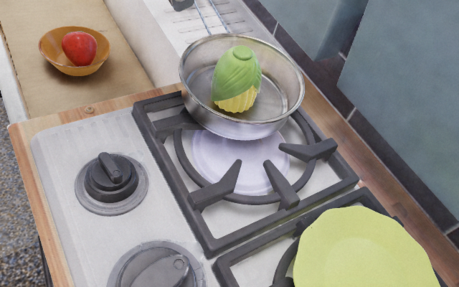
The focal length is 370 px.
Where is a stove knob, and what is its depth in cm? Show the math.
Pixel: (115, 188)
Edge pixels: (86, 171), (136, 187)
Apparent size = √((136 - 86)² + (187 - 171)²) = 52 px
Actual size ≈ 3.5 cm
Distance from the camera = focal length · actual size / apparent size = 370 · 3.5 / 52 = 24.9 cm
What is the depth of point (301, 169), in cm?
29.5
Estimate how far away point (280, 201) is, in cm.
26.2
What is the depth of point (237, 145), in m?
0.287
